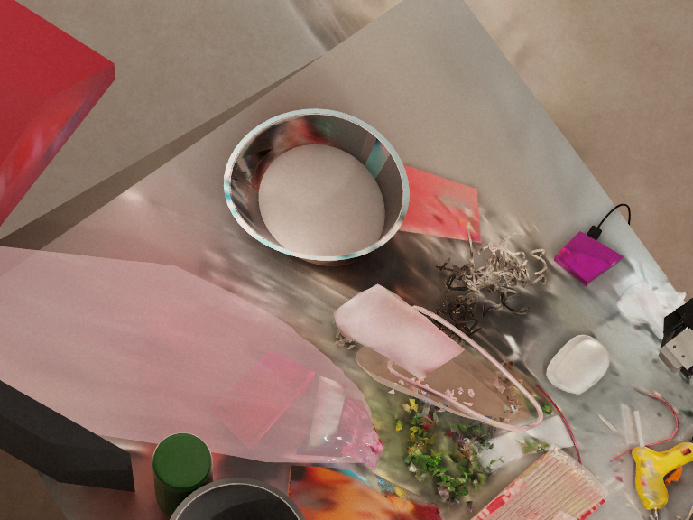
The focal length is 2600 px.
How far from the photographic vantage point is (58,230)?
4.46 meters

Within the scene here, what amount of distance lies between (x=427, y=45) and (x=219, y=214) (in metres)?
0.49

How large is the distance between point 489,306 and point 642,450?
1.182ft

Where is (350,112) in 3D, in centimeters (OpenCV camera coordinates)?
(0.7, -25.9, 455.9)

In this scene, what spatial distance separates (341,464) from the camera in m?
4.33

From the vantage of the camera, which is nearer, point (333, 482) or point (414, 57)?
point (333, 482)

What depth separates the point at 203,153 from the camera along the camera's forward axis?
452.0 centimetres

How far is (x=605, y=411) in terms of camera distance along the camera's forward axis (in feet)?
14.36

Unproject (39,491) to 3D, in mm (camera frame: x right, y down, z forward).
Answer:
(-596, 449, 5044)

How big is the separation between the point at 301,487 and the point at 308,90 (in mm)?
726

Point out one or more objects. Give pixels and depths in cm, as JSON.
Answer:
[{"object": "pink sheet", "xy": [440, 211], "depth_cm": 448.8}, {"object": "tissue", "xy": [652, 301], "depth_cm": 445.1}, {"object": "green leaves", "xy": [468, 445], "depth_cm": 433.4}, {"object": "magenta battery", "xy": [577, 261], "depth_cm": 445.2}, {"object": "steel bowl", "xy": [343, 175], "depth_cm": 450.3}, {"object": "pale pink container", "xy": [421, 357], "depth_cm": 429.0}]

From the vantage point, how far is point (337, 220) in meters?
4.47

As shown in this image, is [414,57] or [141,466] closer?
[141,466]

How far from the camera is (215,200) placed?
4.49 meters

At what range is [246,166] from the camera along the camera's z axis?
4.46 m

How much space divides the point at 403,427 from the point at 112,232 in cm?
60.5

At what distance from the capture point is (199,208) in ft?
14.70
